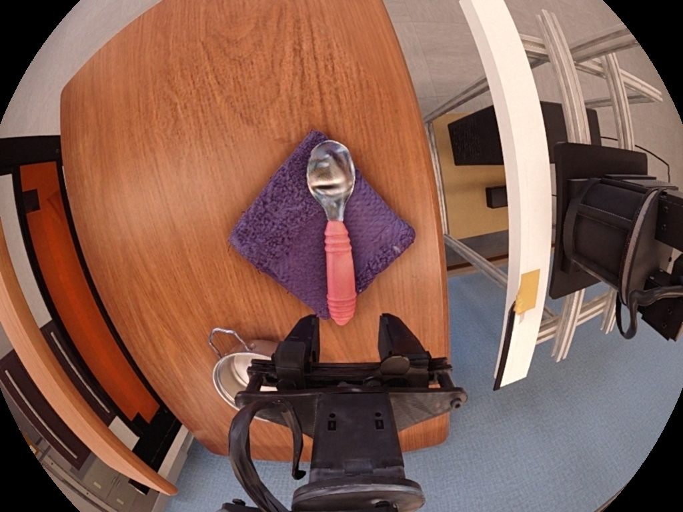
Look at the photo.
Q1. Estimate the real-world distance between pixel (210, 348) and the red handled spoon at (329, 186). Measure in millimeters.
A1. approx 200 mm

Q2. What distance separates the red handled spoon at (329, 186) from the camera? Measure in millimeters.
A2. Close to 158 mm.

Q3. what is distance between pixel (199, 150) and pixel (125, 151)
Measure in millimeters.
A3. Estimated: 92 mm.

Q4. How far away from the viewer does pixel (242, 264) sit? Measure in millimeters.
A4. Close to 194 mm.

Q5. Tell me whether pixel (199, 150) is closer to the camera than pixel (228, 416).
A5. yes

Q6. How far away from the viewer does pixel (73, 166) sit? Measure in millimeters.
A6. Its depth is about 160 mm.

